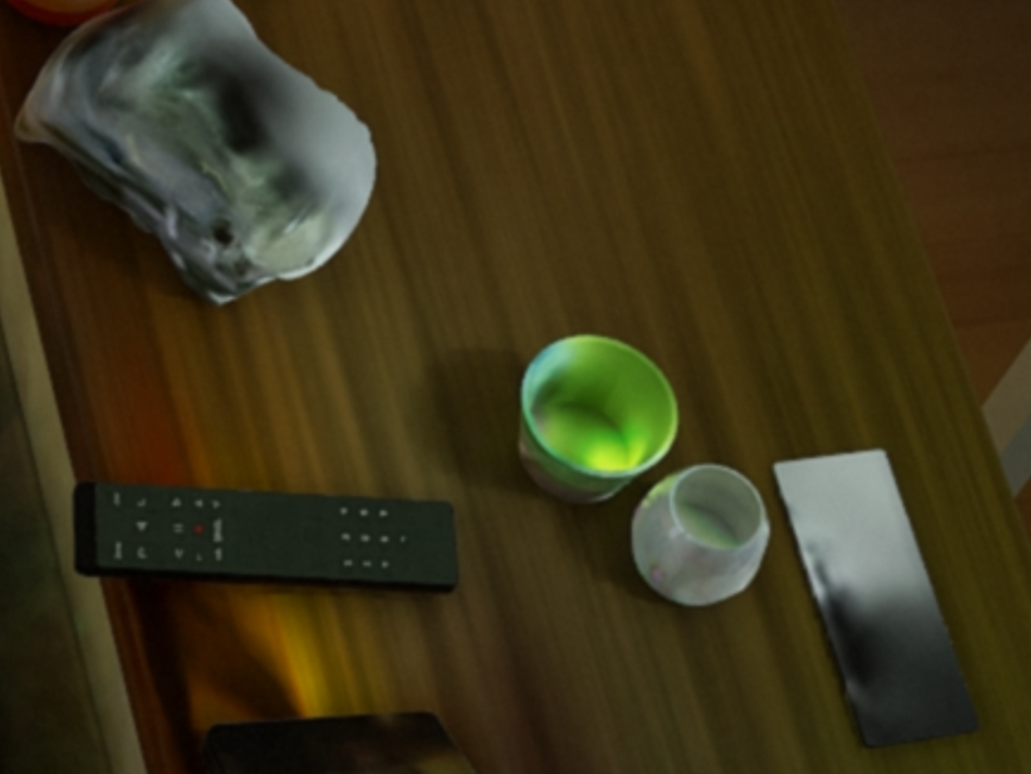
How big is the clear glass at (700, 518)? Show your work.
Actual size ≈ 6.7 cm
Endpoints: (700, 465), (700, 604)
Size in pixels = 604 − 465 = 139 px
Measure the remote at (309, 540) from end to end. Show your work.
Actual size ≈ 17.8 cm
Endpoints: (73, 528), (455, 548)
Size in pixels = √((455 − 73)² + (548 − 528)²) = 383 px
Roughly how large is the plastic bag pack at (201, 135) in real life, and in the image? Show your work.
Actual size ≈ 16.1 cm
Endpoints: (79, 28), (334, 251)
Size in pixels = √((334 − 79)² + (251 − 28)²) = 339 px
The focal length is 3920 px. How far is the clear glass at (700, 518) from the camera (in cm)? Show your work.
Depth = focal length × actual size / size in pixels = 3920 × 6.7 / 139 = 188.9 cm
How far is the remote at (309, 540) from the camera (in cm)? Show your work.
Depth = focal length × actual size / size in pixels = 3920 × 17.8 / 383 = 182.2 cm
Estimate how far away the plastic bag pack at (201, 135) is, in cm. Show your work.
Depth = focal length × actual size / size in pixels = 3920 × 16.1 / 339 = 186.2 cm
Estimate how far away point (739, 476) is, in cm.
182.4
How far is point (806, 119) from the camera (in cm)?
198.3
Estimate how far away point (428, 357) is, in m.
1.875
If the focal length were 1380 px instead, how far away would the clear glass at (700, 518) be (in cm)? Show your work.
Depth = focal length × actual size / size in pixels = 1380 × 6.7 / 139 = 66.5 cm
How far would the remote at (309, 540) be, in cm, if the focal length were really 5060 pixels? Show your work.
Depth = focal length × actual size / size in pixels = 5060 × 17.8 / 383 = 235.2 cm
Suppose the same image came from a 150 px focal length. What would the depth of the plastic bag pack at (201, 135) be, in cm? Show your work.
Depth = focal length × actual size / size in pixels = 150 × 16.1 / 339 = 7.1 cm
